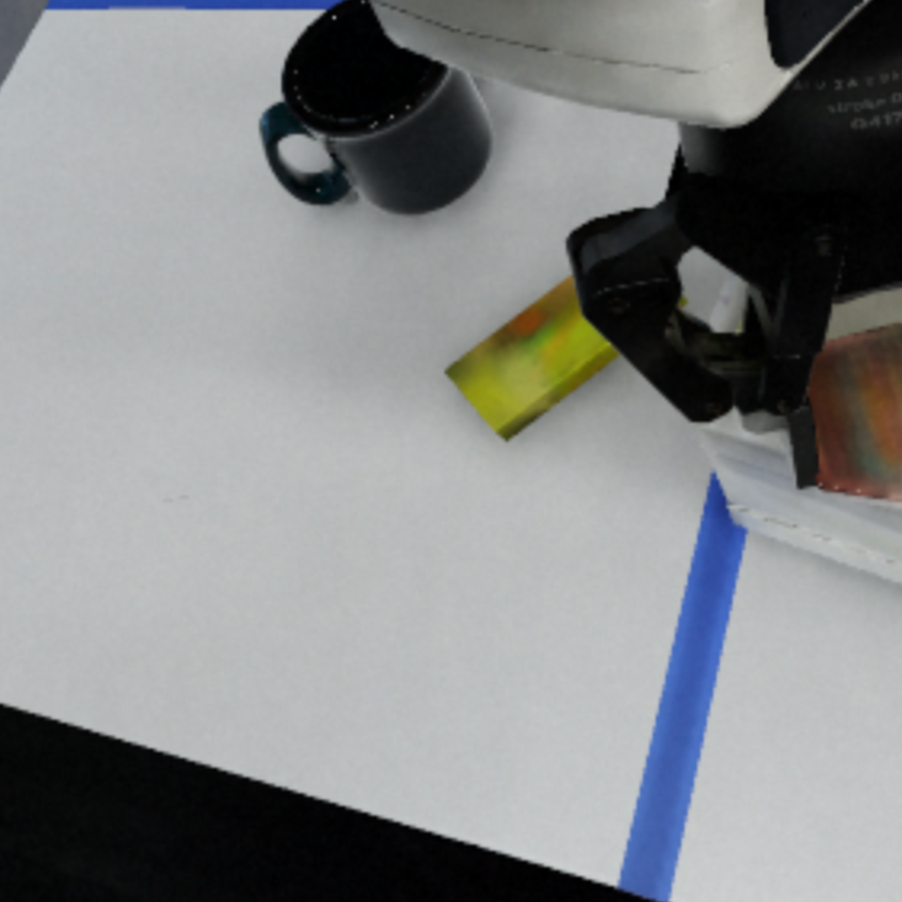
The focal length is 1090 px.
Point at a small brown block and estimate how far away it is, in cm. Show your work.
Location: (871, 462)
Edge pixels: (838, 336), (894, 508)
Apparent span = √((894 - 838)² + (508 - 336)²) = 181 px
Real span ≈ 5.3 cm
Distance from the camera = focal length · real span / apparent span = 1090 · 5.3 / 181 = 31.9 cm
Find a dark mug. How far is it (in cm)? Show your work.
Location: (427, 139)
Edge pixels: (284, 57), (457, 198)
Apparent span = √((457 - 284)² + (198 - 57)²) = 223 px
Real span ≈ 12.7 cm
Distance from the camera = focal length · real span / apparent span = 1090 · 12.7 / 223 = 62.1 cm
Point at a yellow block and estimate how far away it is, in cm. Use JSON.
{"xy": [545, 334], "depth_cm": 59.6}
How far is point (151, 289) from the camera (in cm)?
70.8
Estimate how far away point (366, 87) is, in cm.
68.3
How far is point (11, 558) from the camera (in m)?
0.644
